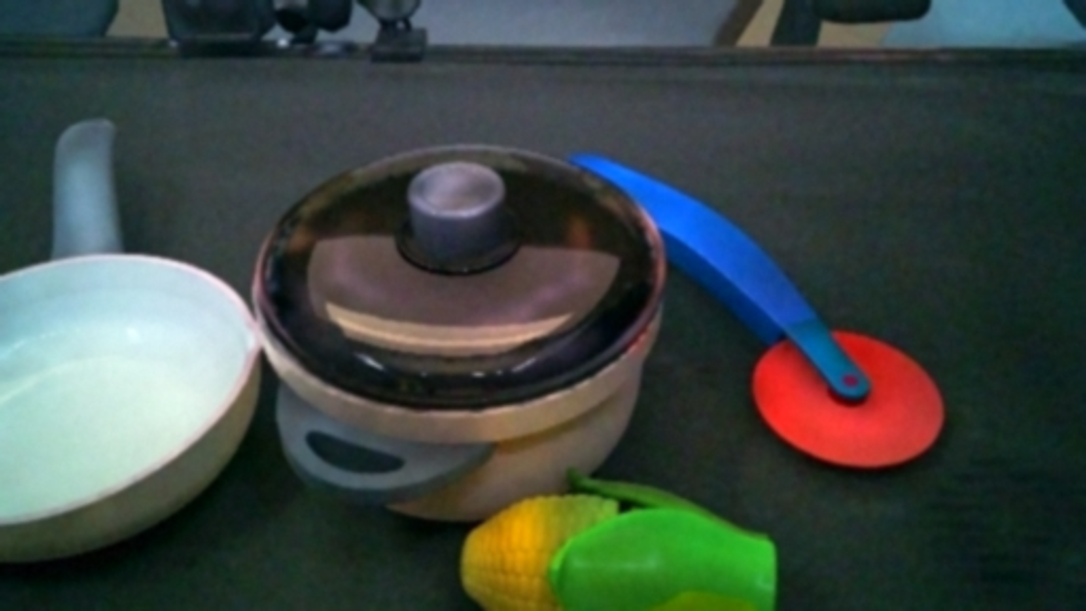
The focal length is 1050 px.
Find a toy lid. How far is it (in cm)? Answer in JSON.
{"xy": [421, 228], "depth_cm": 28.2}
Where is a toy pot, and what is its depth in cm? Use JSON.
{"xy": [391, 446], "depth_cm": 26.3}
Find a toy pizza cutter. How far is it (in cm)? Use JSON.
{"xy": [853, 393], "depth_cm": 32.5}
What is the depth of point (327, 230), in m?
0.298
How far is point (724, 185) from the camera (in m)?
0.434
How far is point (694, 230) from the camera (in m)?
0.388
